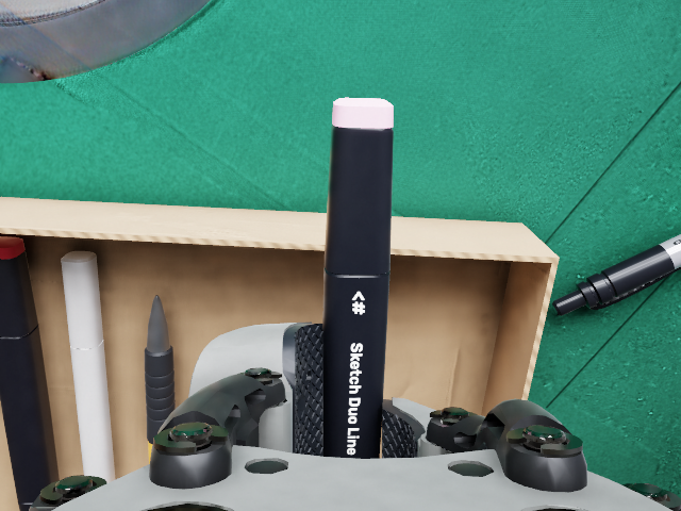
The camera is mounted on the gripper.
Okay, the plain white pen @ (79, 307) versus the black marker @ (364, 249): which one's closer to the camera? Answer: black marker
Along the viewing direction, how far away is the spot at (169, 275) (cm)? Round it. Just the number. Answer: 23
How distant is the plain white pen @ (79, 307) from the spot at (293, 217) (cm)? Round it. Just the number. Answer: 9
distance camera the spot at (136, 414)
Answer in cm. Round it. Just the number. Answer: 25
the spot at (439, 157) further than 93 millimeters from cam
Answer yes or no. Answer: Yes.
